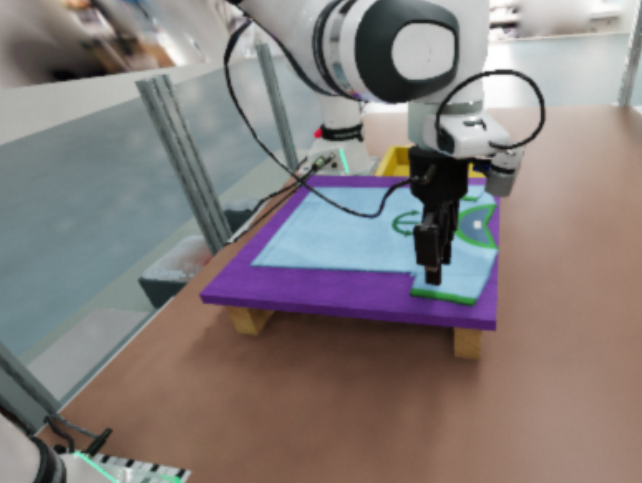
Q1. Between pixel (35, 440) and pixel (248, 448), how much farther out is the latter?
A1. ~10.5 cm

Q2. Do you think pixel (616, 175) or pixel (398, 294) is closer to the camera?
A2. pixel (398, 294)

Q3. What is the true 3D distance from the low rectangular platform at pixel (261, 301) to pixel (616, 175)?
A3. ~98.8 cm

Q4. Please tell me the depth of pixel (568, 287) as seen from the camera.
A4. ~63.8 cm

